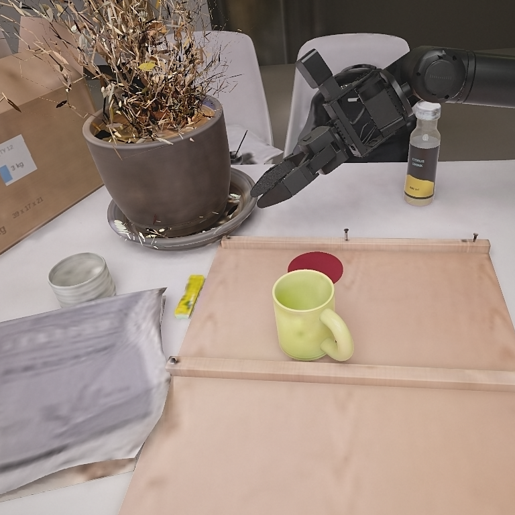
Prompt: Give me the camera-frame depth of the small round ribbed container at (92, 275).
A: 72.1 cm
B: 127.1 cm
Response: A

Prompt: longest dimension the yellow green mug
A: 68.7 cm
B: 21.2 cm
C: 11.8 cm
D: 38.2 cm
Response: C

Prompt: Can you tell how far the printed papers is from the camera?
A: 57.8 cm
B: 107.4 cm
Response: A

